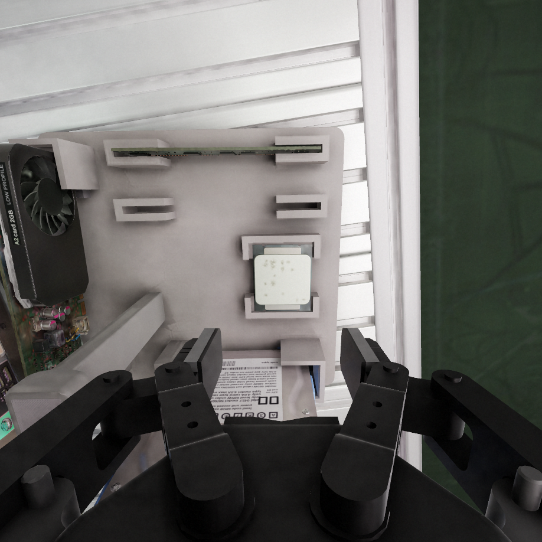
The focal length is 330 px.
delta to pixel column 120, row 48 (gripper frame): 0.109 meters to the left, 0.165 meters up, 0.120 meters forward
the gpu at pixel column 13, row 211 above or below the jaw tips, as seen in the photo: above
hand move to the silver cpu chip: 0.001 meters to the right, 0.010 meters up, 0.102 meters forward
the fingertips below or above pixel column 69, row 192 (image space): below
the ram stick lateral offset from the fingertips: 0.053 meters to the left
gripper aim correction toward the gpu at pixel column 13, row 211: 0.143 meters to the left, 0.061 meters up
